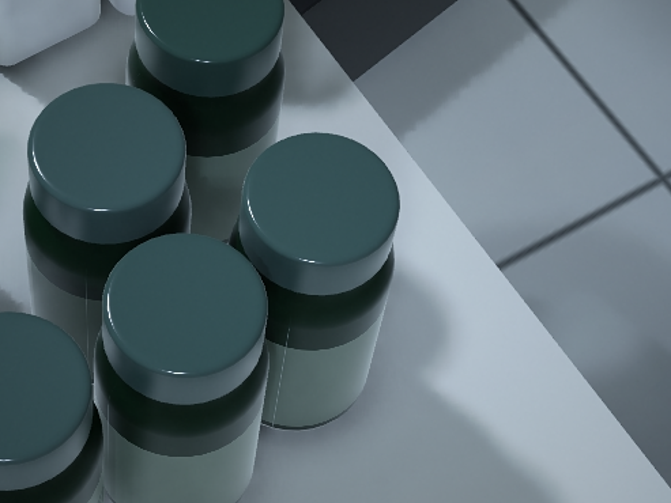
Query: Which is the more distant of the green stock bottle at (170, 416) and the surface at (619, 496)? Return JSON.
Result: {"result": "surface at (619, 496)"}
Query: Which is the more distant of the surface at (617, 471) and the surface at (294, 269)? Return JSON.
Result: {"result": "surface at (617, 471)"}
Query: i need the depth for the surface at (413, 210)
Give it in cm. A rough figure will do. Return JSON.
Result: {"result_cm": 63}
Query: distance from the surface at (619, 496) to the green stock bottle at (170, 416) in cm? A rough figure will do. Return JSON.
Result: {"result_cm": 16}
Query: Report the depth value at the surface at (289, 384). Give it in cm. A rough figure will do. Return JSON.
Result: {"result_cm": 55}
